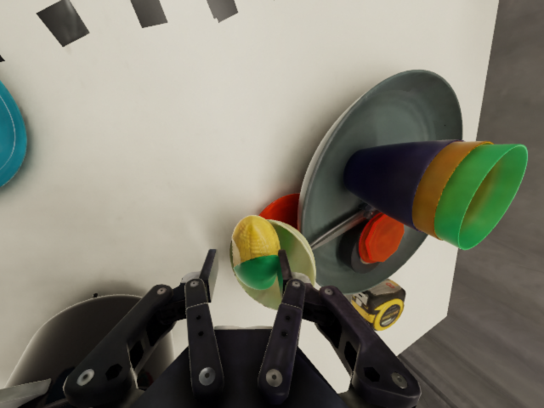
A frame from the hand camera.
Question: Camera-to-toy corn at 259,246 range (millimeters)?
Answer: 158 millimetres

Question: what depth is the dark blue cup at 381,167 at
Answer in millimeters.
Answer: 197 millimetres

Question: Judge whether the green cup at 467,210 lies more than 140 millimetres away from the camera.
Answer: yes

Question: Which object has the greater depth, the orange cup at 425,221 or the utensil at 359,218?
Answer: the utensil

Question: how far between point 108,33 and the orange cup at 425,221
Answer in millimeters.
Answer: 254 millimetres

Question: Work out how far point 463,33 is from the camera's viewpoint. Answer in millimeters.
Answer: 272 millimetres

Question: Are the camera and point 487,2 more than 620 millimetres apart?
Answer: no

Question: Estimate depth: point 163,319. Answer in millimeters.
Answer: 119 millimetres

